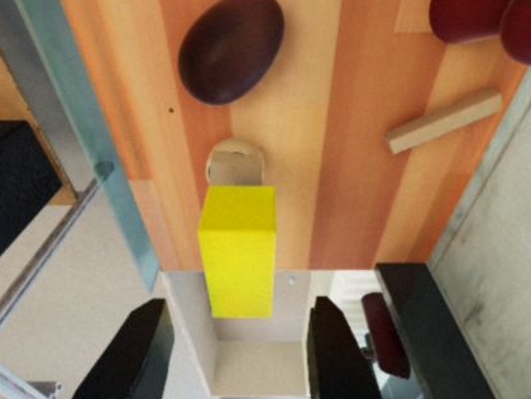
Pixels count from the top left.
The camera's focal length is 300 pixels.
Between the yellow block near (238, 221) and the pale wooden stick near (426, 129), which is further from where the shot was taken? The more distant is the pale wooden stick.
Let's figure out how wide the yellow block near (238, 221) is. (Unit: mm) 28 mm wide.
Work out how long the dark brown egg near (214, 52) is. (Unit: mm) close to 56 mm
depth from camera for the dark brown egg near (214, 52)
(Unit: mm) Roughly 126 mm.
